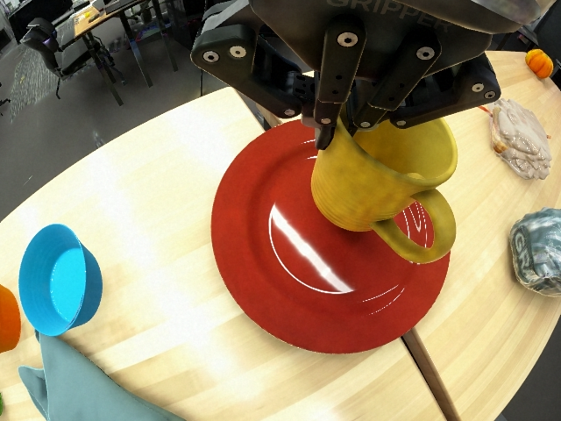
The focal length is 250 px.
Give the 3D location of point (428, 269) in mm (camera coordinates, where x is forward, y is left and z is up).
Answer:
(226, -154, -62)

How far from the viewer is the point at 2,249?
0.22m

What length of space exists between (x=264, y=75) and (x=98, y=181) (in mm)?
294

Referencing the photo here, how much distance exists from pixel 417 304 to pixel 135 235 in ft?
1.00

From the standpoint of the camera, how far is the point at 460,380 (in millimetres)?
195

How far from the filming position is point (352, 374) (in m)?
0.20

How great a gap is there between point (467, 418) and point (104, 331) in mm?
444

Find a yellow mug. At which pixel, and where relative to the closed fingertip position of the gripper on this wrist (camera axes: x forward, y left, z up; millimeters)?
[352, 168], offset (-25, -8, -26)

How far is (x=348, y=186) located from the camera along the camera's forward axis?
5.98 inches

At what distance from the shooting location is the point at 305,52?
73 mm

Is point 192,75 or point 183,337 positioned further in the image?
point 192,75

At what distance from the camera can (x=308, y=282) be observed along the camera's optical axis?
9.11 inches

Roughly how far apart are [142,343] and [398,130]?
0.31 metres

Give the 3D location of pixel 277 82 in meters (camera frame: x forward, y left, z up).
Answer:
(0.116, 0.002, 0.065)

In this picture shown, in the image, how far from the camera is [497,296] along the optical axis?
0.23 meters

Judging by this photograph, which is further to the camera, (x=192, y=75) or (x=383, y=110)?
(x=192, y=75)

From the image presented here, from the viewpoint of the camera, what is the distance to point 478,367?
0.20 metres

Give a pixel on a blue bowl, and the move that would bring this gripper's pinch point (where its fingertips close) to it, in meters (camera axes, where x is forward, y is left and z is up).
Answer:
(75, 294), offset (0.049, 0.269, -0.146)

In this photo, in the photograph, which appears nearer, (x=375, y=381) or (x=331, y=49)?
(x=331, y=49)
